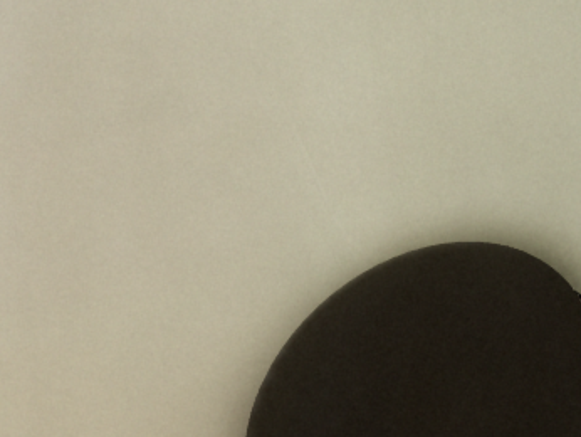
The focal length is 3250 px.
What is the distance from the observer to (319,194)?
599 mm

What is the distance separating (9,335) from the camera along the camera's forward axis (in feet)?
2.008

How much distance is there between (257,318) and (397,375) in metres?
0.051

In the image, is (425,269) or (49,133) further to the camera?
(49,133)

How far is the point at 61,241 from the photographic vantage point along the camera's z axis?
2.038 feet

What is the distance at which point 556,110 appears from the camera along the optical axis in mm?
582

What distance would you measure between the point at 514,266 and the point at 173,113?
0.104m

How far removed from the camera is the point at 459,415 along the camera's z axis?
1.752 feet

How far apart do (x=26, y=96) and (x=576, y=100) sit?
0.408 feet

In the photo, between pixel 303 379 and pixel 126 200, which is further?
pixel 126 200

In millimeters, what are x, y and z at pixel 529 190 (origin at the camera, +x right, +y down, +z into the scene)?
(42, -5, 575)

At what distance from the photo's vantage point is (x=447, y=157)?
0.589m

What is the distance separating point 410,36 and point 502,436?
10.9 cm

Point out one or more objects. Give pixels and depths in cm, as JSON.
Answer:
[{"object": "black drain stopper", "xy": [380, 394], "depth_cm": 54.4}]

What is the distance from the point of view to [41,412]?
23.54 inches

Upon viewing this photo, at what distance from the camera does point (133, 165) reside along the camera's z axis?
62.5 centimetres

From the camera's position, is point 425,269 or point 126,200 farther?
point 126,200

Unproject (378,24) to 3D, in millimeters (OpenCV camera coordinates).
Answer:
(17, -37, 617)
